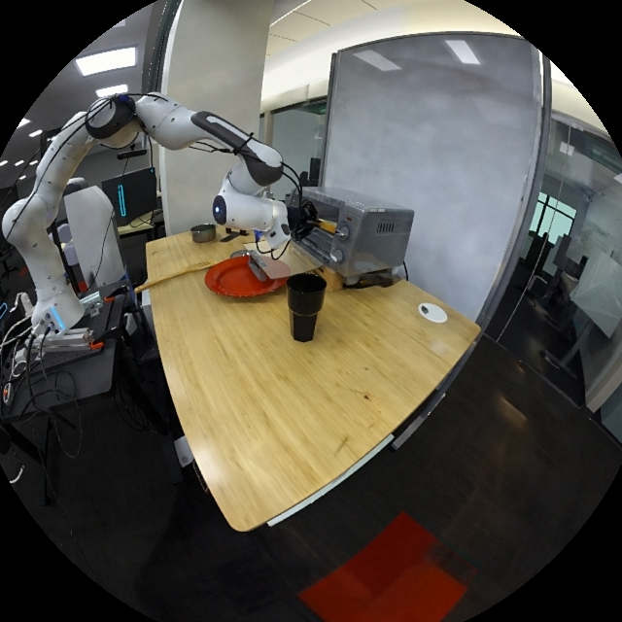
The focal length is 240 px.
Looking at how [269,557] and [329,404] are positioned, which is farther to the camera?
[269,557]

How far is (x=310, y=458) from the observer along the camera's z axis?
0.986ft

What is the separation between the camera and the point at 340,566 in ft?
1.829

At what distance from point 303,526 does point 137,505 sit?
30.22 inches

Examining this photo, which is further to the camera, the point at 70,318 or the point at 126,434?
the point at 126,434

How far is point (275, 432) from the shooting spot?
0.330 metres

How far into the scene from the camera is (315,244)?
0.731m

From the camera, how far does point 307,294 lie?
41.3cm

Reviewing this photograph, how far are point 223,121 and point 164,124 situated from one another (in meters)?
0.136

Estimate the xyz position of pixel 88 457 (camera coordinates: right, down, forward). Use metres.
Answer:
(-1.205, 0.794, 0.712)

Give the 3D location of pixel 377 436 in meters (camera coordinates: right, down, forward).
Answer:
(0.105, 0.199, 0.332)

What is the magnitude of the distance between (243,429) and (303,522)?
812mm

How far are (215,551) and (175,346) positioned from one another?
35.80 inches

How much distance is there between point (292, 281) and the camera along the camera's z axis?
46.4 cm

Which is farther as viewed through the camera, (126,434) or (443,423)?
(443,423)

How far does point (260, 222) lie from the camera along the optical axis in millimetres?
537

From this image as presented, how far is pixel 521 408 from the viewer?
3.844 feet

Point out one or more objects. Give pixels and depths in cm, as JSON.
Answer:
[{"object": "black cup", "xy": [304, 323], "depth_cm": 45.9}, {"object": "wooden spatula", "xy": [193, 267], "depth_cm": 72.1}, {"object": "metal pot", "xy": [200, 234], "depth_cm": 90.3}]
